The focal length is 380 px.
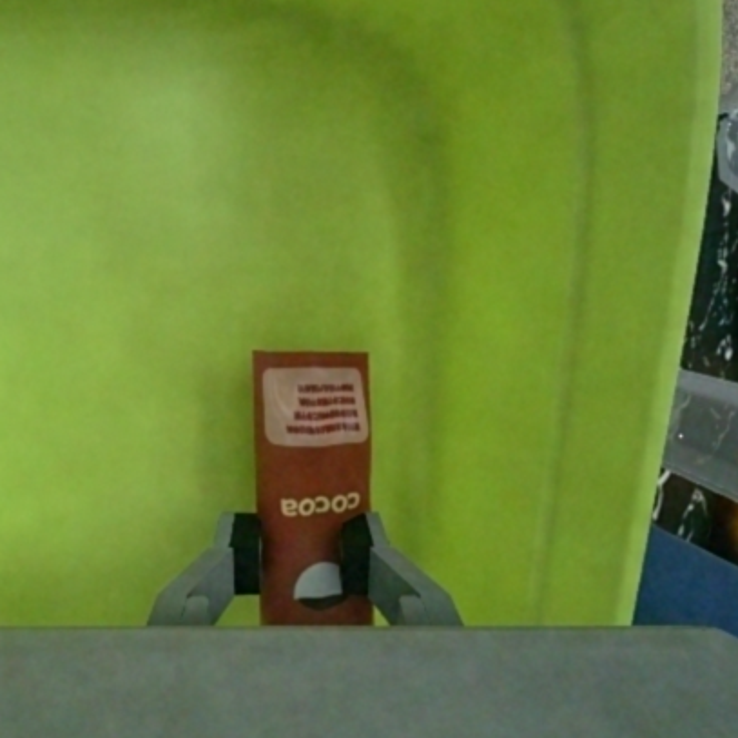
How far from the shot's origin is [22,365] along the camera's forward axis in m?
0.11

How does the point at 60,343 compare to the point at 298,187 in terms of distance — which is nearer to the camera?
the point at 60,343

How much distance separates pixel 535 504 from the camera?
0.17m

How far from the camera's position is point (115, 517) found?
14.2cm

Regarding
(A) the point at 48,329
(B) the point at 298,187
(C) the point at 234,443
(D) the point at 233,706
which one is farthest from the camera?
(C) the point at 234,443

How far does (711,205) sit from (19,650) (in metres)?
0.37

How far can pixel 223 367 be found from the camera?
14.5 cm

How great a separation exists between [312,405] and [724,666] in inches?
3.95

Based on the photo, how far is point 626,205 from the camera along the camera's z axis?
0.13 m

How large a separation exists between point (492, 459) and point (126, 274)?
6.49 inches

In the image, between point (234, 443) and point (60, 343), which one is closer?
point (60, 343)

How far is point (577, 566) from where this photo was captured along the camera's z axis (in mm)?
172

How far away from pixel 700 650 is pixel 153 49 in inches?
8.23

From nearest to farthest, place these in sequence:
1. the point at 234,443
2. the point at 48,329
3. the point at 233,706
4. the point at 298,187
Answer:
the point at 233,706 < the point at 48,329 < the point at 298,187 < the point at 234,443

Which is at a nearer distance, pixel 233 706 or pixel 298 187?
pixel 233 706

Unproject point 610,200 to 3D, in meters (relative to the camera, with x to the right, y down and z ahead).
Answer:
(0.070, -0.055, 0.129)

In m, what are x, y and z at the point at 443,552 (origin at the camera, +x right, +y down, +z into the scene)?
(0.029, 0.085, 0.219)

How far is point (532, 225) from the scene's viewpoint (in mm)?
145

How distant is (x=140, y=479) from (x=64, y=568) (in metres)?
0.04

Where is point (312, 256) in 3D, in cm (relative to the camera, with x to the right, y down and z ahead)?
(-2.6, -4.8, 14.9)

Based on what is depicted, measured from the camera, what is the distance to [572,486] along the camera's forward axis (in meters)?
0.17

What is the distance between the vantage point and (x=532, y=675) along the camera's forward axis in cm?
9.3

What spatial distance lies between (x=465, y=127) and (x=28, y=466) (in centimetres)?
20.7
